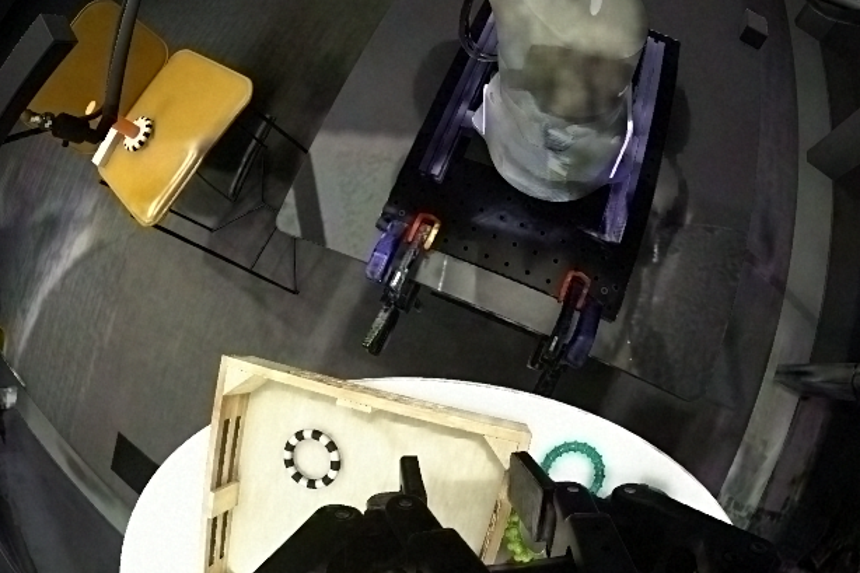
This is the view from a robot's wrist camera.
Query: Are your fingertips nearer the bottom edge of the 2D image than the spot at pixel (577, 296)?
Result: Yes.
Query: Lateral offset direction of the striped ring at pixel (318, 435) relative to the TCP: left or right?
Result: The striped ring at pixel (318, 435)? left.
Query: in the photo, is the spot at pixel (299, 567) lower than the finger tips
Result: Yes.
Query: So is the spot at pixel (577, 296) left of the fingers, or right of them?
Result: Right, no doubt.
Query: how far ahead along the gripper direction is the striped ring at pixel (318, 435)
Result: About 8.6 in, forward only.
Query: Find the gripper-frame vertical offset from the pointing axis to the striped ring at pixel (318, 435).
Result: Shift 2.6 in down.
